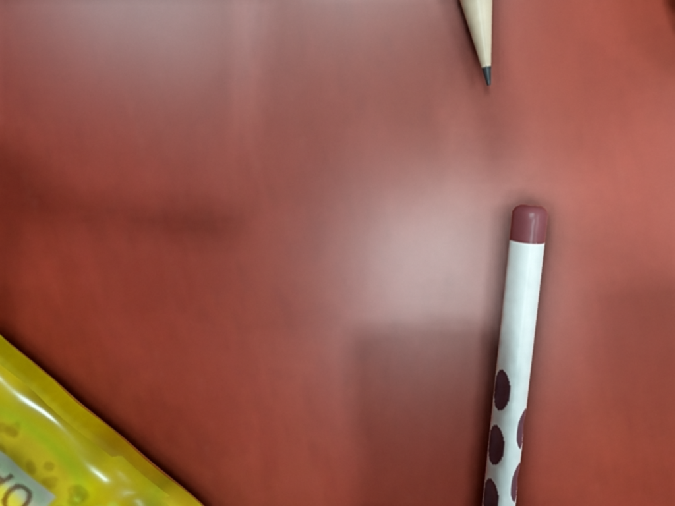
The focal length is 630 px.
Distance of the white spotted pencil @ (x=528, y=288) from camera < 7 cm?
A. Yes
B. No
B.
Distance of pixel (x=323, y=161) from camera < 30 cm?
A. No
B. Yes
B.
Distance of pixel (x=370, y=411) from camera < 10 cm?
A. No
B. Yes
A.
Distance of pixel (x=534, y=485) from camera < 20 cm?
A. Yes
B. No
A.
